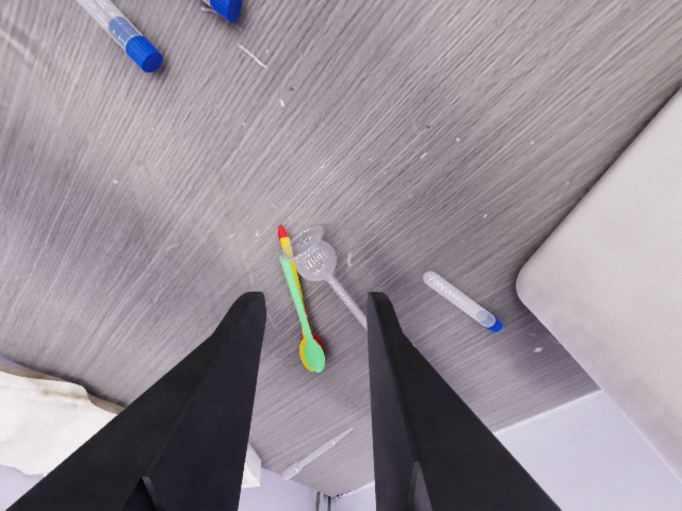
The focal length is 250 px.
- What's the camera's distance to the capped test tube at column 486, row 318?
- Depth: 20.4 cm.
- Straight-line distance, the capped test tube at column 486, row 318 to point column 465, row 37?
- About 19.2 cm.
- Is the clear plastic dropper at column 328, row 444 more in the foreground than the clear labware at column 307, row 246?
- No
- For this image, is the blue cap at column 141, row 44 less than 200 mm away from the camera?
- Yes
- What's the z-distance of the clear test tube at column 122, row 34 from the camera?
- The depth is 11.9 cm.
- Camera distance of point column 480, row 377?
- 25.9 cm from the camera.
